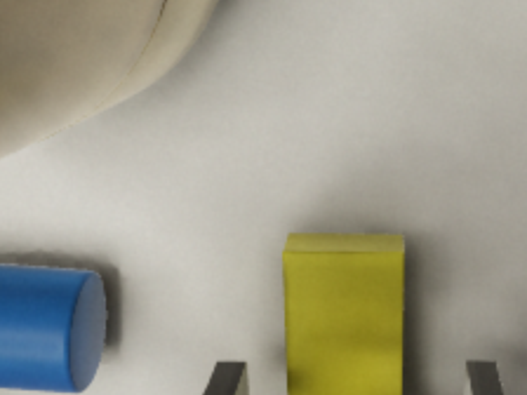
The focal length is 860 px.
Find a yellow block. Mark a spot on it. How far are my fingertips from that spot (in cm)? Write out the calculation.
Where the fingertips would meet: at (357, 391), depth ≈ 21.5 cm
Yellow block: at (342, 391), depth ≈ 22.1 cm
Ahead = object depth - fingertip depth = 22.1 - 21.5 = 0.6 cm
Right of the fingertips ≈ -0.4 cm
Down from the fingertips ≈ 0.1 cm
Distance = sqrt(ahead^2 + right^2 + down^2) = sqrt(0.6^2 + (-0.4)^2 + 0.1^2) = 0.7 cm
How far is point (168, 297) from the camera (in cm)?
22.8
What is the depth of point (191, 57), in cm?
20.9
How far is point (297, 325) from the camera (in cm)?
21.4
